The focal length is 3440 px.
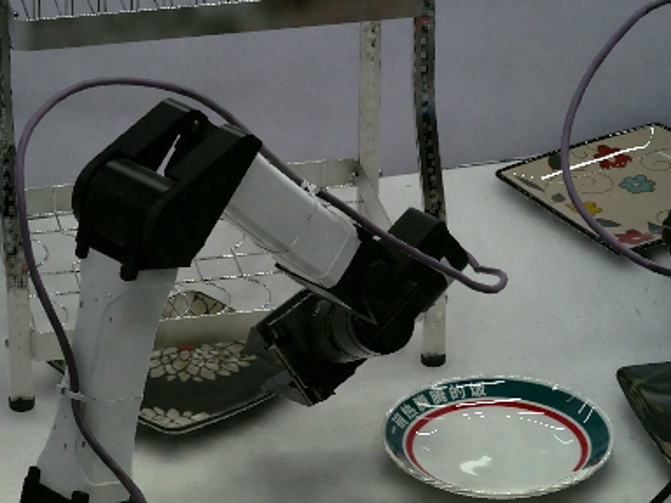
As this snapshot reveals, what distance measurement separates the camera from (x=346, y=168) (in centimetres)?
337.6

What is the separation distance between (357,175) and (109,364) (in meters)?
0.79

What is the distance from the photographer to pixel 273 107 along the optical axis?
3492 millimetres

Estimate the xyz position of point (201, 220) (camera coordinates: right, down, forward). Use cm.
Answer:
(-10.1, -2.3, 260.3)

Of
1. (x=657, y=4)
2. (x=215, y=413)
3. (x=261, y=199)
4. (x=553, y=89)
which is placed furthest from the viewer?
(x=553, y=89)

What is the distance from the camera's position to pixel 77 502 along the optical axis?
263.5cm

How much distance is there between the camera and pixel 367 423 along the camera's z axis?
3080 millimetres

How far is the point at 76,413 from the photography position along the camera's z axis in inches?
103.36

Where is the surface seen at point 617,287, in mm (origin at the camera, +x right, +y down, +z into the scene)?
(271, 34, 3307)

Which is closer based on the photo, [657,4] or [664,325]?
[657,4]

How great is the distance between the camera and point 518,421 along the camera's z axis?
307.1 centimetres

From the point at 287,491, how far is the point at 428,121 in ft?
1.23

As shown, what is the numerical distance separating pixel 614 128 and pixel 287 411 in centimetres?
68.1

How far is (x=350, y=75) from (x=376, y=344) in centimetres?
70.8

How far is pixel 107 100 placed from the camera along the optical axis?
135.29 inches

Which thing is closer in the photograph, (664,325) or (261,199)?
(261,199)

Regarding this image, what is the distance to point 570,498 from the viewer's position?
296.9cm
